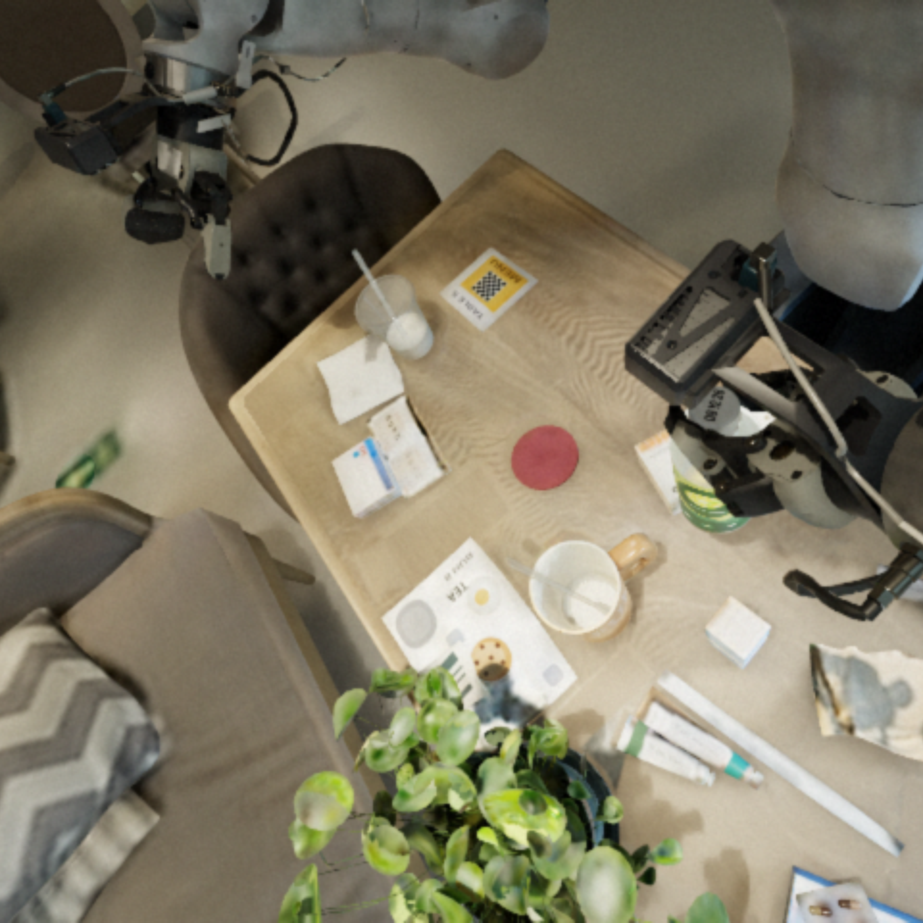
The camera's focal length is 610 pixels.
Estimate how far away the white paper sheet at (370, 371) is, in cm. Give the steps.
Physical size ≈ 11.6 cm
Opposite edges: (329, 392), (394, 360)
Size in the image = √((394 - 329)² + (392 - 360)²) = 72 px
Depth = focal length · physical size / size in the image = 610 · 11.6 / 72 = 98.3 cm
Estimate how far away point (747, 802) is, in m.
0.592
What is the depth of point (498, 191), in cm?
99.8
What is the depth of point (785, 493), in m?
0.290
